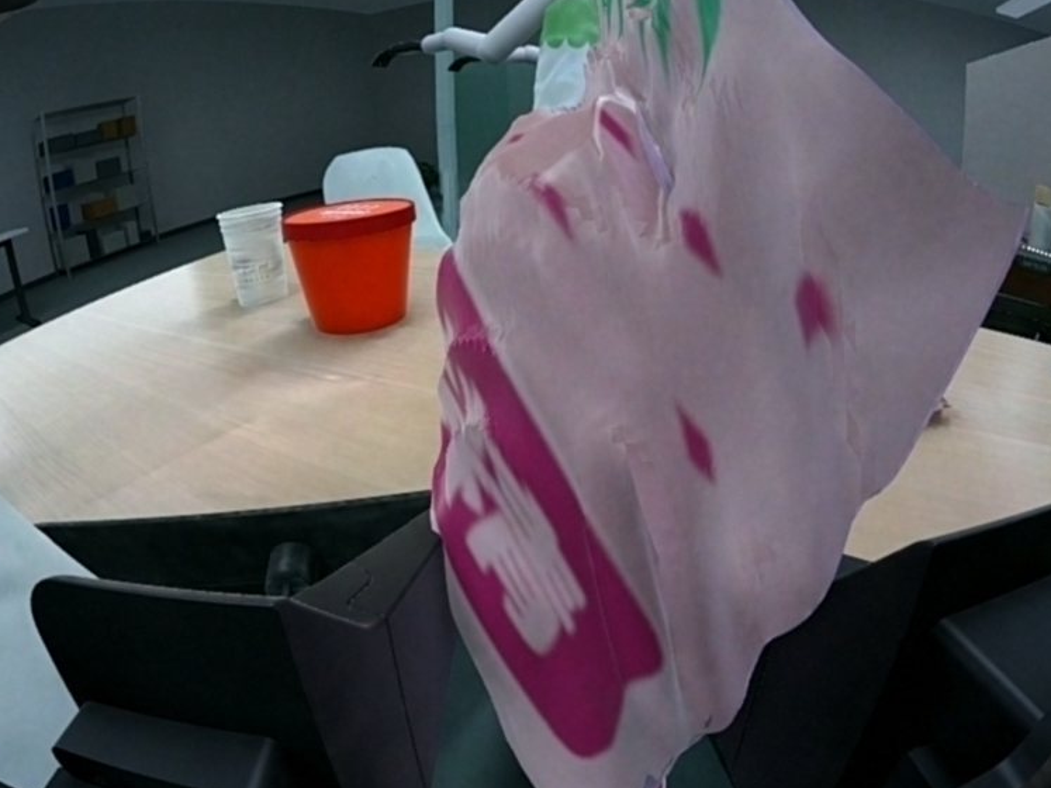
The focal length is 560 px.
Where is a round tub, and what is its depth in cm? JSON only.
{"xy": [338, 289], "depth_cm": 43.1}
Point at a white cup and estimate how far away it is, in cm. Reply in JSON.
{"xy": [259, 224], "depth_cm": 50.9}
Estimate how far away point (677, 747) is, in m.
0.068
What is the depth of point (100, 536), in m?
0.180
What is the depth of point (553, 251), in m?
0.061
